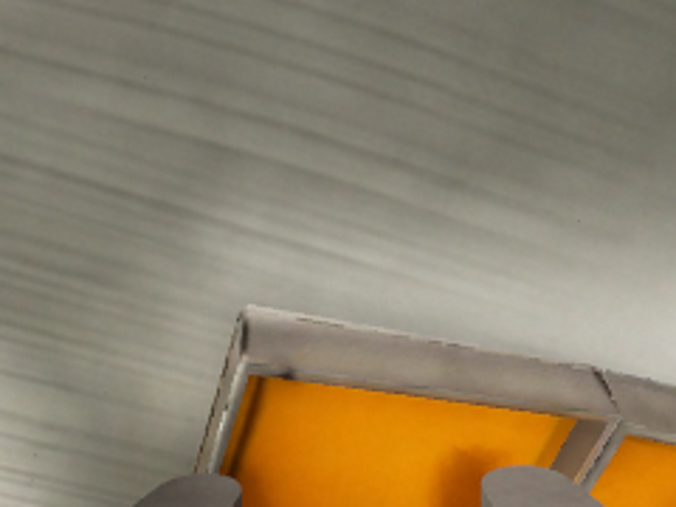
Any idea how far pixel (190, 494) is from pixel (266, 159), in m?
~0.11 metres.
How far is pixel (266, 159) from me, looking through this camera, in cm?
~28 centimetres.
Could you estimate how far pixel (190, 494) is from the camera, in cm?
~20 centimetres.
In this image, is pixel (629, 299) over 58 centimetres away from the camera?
No.
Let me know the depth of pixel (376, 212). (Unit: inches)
~12 inches.
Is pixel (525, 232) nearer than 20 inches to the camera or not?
Yes.
